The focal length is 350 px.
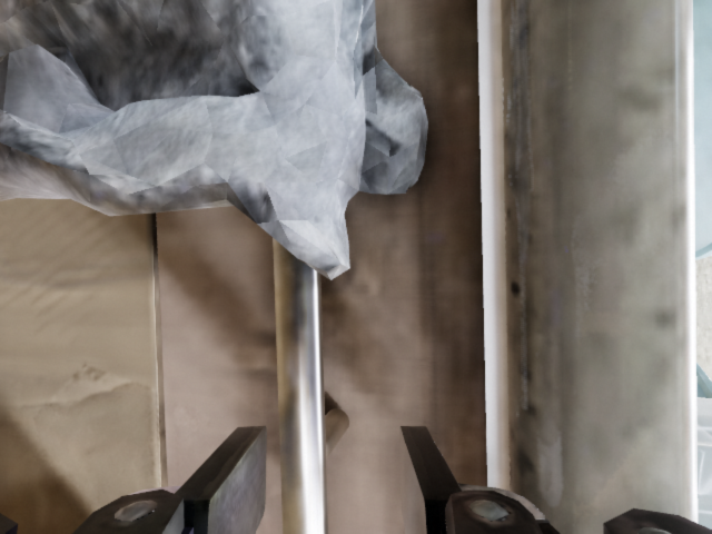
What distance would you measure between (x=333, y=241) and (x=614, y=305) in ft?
0.188

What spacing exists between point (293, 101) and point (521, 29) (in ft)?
0.160

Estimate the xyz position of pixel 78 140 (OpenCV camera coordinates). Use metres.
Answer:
(-0.057, -0.026, 0.071)

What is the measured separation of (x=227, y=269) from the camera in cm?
12.8

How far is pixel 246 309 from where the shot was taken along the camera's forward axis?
0.413ft

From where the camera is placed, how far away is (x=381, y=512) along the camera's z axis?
0.373ft

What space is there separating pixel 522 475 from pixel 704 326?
27.39 inches

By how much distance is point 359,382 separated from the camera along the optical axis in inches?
4.50

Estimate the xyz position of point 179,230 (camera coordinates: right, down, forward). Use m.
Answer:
(-0.068, -0.014, 0.134)

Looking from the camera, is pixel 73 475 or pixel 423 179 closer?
pixel 423 179

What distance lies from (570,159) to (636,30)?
24 mm

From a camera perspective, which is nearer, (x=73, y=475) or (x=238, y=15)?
(x=238, y=15)

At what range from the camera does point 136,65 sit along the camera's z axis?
0.083 metres

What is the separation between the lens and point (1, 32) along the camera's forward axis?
8.4 centimetres

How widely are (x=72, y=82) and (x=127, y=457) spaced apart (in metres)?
0.141

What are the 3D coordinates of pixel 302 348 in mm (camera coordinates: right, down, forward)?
(-13, 20, 85)

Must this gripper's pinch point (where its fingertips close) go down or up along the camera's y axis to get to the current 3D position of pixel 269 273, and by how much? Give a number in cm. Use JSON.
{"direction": "up", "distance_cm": 4.9}

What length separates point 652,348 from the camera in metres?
0.062

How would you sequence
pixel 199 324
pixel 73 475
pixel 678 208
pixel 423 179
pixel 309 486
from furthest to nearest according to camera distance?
pixel 73 475, pixel 199 324, pixel 423 179, pixel 309 486, pixel 678 208

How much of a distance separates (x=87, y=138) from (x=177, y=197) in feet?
0.074

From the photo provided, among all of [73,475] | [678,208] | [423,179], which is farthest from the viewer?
[73,475]

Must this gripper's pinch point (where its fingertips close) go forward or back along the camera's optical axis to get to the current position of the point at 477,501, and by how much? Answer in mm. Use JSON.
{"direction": "back", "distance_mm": 42}

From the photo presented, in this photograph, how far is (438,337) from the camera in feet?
0.350

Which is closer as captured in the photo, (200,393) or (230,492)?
(230,492)

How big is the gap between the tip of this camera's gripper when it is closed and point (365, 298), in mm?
48

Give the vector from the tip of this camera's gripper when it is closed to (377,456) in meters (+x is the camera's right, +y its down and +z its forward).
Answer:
(0.013, 0.010, 0.023)

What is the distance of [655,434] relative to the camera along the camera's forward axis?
62 mm
